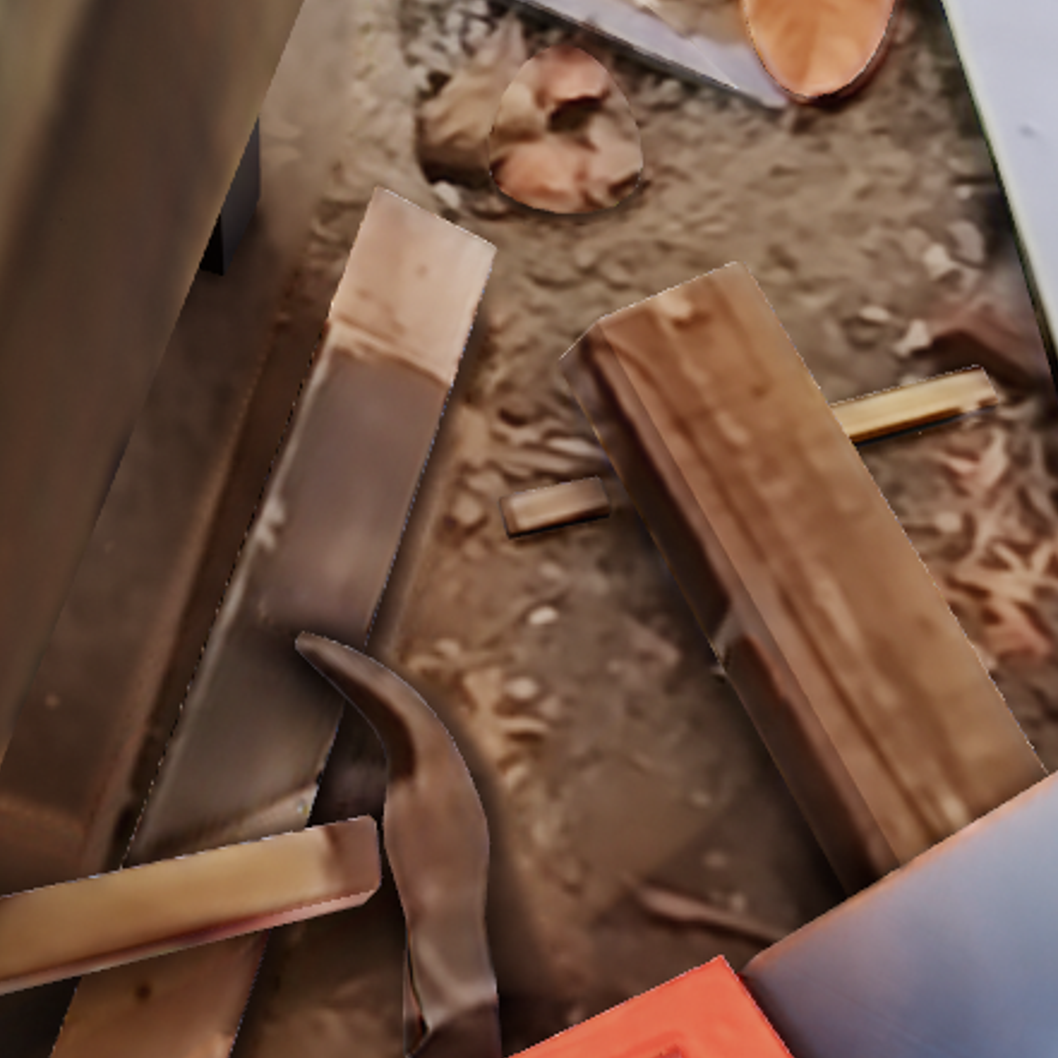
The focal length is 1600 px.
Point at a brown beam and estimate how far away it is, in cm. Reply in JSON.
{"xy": [701, 447], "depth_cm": 52.2}
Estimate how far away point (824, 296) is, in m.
0.615
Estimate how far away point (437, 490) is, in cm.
56.5
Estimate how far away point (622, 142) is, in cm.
63.5
